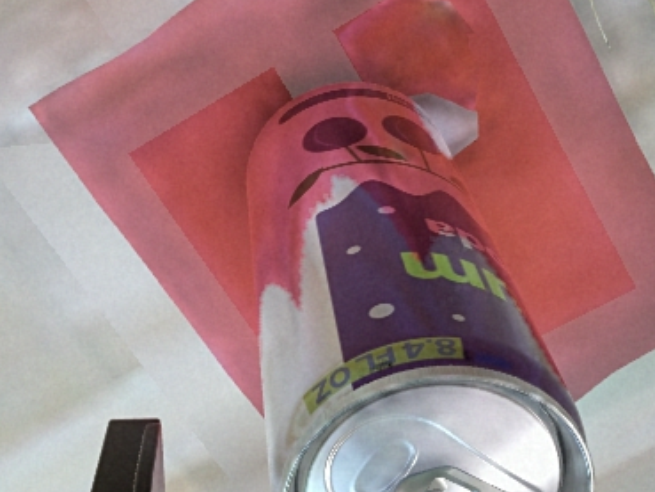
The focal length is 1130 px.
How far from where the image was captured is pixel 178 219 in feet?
1.00

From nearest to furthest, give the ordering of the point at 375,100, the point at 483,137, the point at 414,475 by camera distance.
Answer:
the point at 414,475 → the point at 375,100 → the point at 483,137

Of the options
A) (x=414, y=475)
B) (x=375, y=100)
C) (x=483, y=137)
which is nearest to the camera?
(x=414, y=475)

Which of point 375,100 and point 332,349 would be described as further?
point 375,100

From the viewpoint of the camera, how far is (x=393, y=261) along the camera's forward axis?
7.88 inches

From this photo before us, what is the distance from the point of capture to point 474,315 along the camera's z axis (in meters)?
0.19

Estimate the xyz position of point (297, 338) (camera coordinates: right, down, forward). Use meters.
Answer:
(-0.005, 0.016, 0.195)

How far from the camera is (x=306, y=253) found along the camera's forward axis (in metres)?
0.22

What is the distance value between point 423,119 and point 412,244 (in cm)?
7.8

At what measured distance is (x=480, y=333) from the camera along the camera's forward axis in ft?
0.59

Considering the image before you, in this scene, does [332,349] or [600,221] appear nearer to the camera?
[332,349]

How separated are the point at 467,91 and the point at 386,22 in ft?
0.10

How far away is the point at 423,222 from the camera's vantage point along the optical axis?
0.21 m

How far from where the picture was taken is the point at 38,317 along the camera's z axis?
317mm

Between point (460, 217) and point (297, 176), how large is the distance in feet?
0.13

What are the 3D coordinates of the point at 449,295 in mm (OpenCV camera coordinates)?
(20, 8, 190)

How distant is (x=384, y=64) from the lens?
11.38 inches

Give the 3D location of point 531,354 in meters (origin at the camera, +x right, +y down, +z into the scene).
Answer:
(0.033, 0.017, 0.184)

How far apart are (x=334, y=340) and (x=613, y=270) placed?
0.527 ft

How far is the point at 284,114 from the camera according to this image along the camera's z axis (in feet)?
0.92

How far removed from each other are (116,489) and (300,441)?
1.91 inches

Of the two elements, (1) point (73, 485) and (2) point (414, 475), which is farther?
(1) point (73, 485)

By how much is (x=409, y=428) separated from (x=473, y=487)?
0.01 meters
